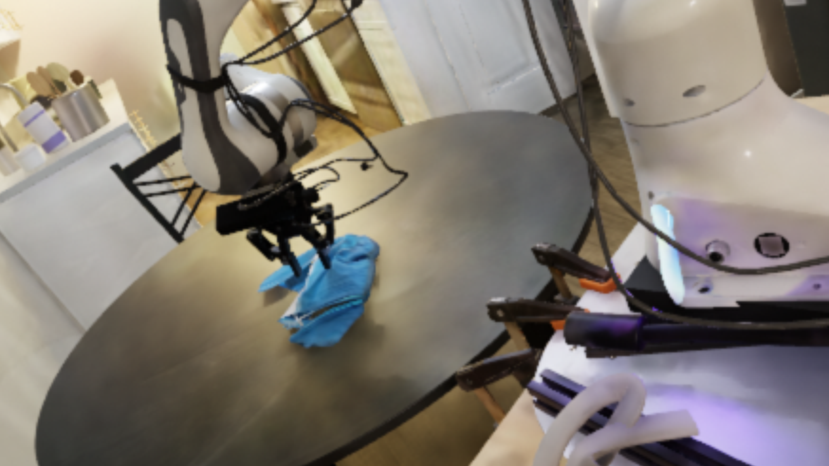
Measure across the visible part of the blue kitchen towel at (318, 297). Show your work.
Real size ≈ 17.0 cm
Endpoints: (280, 321), (375, 263)
Apparent size = √((375 − 280)² + (321 − 263)²) = 111 px
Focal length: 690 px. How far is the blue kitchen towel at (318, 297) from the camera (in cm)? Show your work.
Depth = focal length × real size / apparent size = 690 × 17.0 / 111 = 105.7 cm
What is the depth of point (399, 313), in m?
0.979
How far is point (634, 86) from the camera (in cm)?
49.8
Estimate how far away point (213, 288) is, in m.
1.337
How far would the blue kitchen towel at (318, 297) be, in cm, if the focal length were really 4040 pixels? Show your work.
Depth = focal length × real size / apparent size = 4040 × 17.0 / 111 = 618.7 cm
